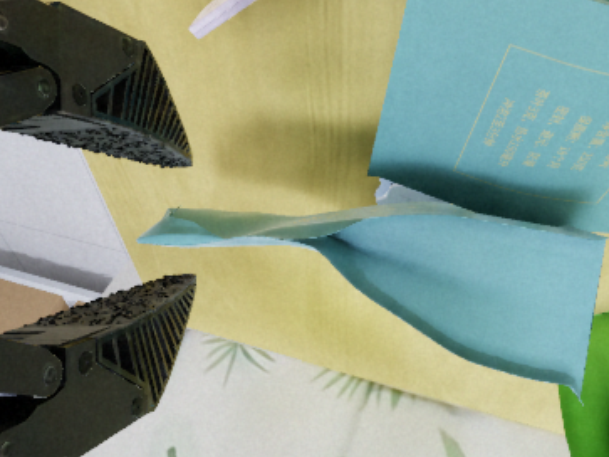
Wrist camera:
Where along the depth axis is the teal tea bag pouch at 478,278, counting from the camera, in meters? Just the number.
0.250
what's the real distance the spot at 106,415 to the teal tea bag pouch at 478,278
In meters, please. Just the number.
0.164
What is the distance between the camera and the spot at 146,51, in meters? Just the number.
0.162
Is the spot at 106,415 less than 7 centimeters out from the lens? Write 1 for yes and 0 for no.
0
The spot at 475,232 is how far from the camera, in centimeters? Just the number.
24.7
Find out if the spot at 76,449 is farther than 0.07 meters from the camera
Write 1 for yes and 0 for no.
1
